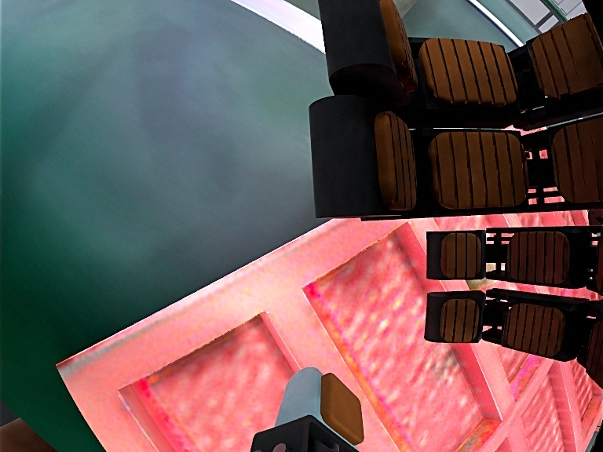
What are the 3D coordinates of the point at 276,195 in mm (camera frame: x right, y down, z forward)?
(-14, -17, 171)

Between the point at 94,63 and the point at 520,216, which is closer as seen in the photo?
the point at 94,63

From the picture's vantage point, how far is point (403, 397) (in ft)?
0.456

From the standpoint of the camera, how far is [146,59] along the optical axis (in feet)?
0.560

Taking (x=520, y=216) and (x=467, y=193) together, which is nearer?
(x=467, y=193)

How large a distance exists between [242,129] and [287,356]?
12.8cm

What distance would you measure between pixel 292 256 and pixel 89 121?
14.5cm

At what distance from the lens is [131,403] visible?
0.092 metres

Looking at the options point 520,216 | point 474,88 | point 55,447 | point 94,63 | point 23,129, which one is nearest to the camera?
point 474,88

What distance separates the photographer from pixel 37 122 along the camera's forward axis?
13.5 cm

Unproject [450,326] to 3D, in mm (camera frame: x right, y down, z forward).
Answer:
(58, 39, 108)

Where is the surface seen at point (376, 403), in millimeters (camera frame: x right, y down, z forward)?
(37, 88, 134)

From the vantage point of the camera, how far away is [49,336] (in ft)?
0.361

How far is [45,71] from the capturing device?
144 mm

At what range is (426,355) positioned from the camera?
0.150 metres

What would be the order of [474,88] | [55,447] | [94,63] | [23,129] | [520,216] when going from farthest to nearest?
[520,216]
[94,63]
[23,129]
[55,447]
[474,88]

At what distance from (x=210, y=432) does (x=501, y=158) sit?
0.142 metres

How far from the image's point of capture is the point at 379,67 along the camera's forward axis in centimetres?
4.3

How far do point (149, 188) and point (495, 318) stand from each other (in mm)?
175

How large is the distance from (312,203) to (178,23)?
174 mm

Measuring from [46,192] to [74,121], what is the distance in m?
0.047

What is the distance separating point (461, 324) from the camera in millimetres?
106

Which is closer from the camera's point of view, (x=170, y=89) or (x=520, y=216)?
(x=170, y=89)
